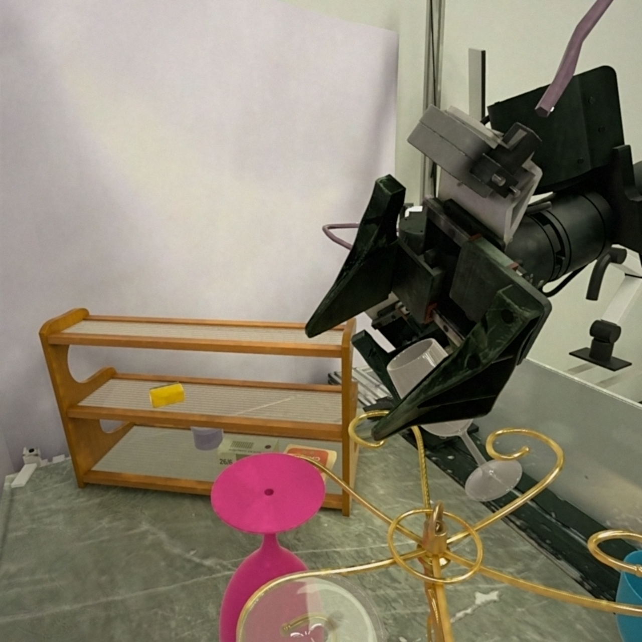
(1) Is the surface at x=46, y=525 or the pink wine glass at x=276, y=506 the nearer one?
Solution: The pink wine glass at x=276, y=506 is in front.
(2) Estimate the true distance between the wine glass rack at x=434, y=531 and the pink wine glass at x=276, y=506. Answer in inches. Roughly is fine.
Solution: I'd say 4in.
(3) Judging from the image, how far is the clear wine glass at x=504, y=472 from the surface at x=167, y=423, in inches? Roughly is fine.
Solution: It comes to 20in.
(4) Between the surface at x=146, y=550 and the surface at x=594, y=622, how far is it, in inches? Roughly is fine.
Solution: roughly 24in
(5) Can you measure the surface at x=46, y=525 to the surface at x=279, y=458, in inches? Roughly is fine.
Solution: It's about 24in.
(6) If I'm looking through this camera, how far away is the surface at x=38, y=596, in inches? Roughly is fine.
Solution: Close to 24in.
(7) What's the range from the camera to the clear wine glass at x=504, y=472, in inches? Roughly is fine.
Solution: Approximately 20in.
